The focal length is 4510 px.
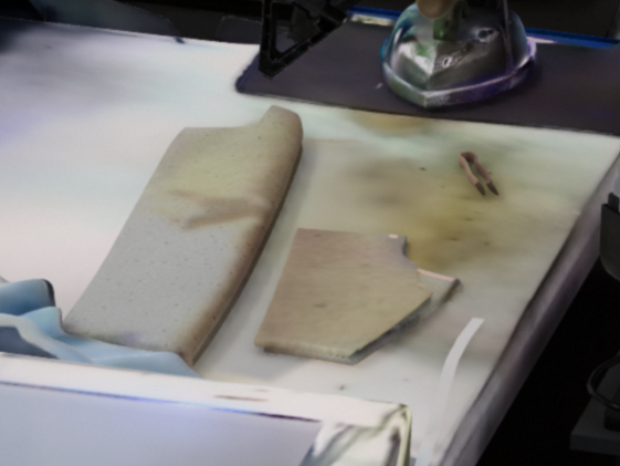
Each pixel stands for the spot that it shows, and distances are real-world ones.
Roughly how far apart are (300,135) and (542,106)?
288 millimetres

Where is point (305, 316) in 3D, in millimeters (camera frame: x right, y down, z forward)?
(-4, 67, 3627)

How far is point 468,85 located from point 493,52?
0.052m

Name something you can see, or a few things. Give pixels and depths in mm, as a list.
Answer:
- white strip (420,464): 3346 mm
- folded fabric (172,272): 3684 mm

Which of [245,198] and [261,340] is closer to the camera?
[261,340]

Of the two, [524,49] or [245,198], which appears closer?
[245,198]

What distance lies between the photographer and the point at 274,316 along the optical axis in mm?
3623

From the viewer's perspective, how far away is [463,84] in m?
4.214

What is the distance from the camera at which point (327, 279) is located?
3.714 m

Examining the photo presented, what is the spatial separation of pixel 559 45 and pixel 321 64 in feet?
0.841

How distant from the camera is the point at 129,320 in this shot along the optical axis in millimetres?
3575

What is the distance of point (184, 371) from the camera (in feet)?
11.426

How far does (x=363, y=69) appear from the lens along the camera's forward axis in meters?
4.314

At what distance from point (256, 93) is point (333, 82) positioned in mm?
85

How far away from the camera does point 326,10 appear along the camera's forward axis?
321.8 centimetres

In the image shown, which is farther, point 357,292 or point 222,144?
point 222,144

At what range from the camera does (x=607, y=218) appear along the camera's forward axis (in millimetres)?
3454

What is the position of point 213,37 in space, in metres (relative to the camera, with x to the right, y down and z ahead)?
(-0.094, -0.191, 4.411)
